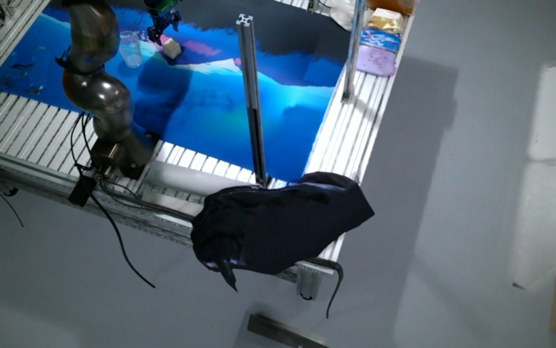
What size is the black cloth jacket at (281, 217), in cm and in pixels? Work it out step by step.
True size ≈ 60.2 cm
Opposite edges: (195, 256), (357, 183)
Size in pixels = √((357 - 195)² + (256 - 183)²) = 178 px
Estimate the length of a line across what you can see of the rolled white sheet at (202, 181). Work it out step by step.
True size ≈ 8.9 cm
Opposite edges: (200, 196), (205, 171)
Size in pixels = √((205 - 200)² + (196 - 171)²) = 25 px
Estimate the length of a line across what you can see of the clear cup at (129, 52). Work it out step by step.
True size ≈ 14.5 cm
Opposite edges: (128, 31), (131, 67)
Size in pixels = √((131 - 128)² + (67 - 31)²) = 36 px
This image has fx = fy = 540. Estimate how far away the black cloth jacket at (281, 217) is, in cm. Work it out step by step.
Depth = focal length · true size / size in pixels = 540 · 60.2 / 178 = 182.6 cm
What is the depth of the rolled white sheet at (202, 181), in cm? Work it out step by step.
Depth = focal length · true size / size in pixels = 540 · 8.9 / 25 = 192.2 cm
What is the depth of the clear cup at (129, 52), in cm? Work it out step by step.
Depth = focal length · true size / size in pixels = 540 · 14.5 / 36 = 217.5 cm
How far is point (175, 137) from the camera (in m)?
2.019
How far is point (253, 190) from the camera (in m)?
1.835
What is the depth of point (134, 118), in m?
2.064
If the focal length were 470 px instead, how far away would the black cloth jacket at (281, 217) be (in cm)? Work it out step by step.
Depth = focal length · true size / size in pixels = 470 · 60.2 / 178 = 159.0 cm
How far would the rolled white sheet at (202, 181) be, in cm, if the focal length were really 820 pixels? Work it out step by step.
Depth = focal length · true size / size in pixels = 820 · 8.9 / 25 = 291.9 cm
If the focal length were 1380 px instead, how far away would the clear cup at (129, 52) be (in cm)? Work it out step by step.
Depth = focal length · true size / size in pixels = 1380 · 14.5 / 36 = 555.8 cm
